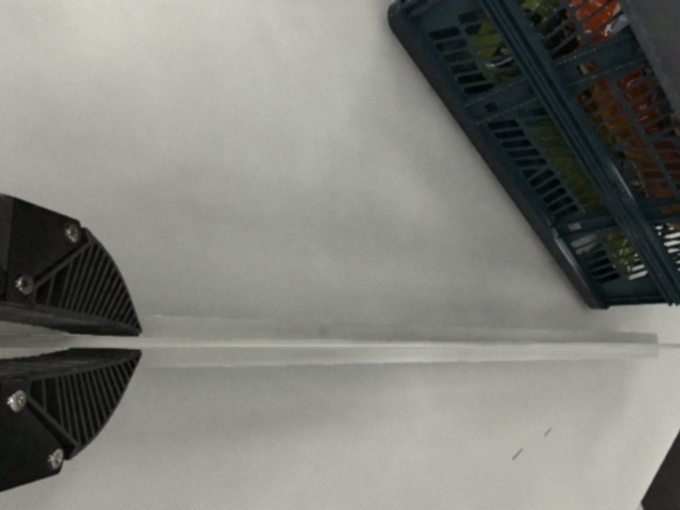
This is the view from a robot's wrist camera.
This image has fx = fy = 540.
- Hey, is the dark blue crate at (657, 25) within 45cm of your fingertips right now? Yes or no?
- Yes.
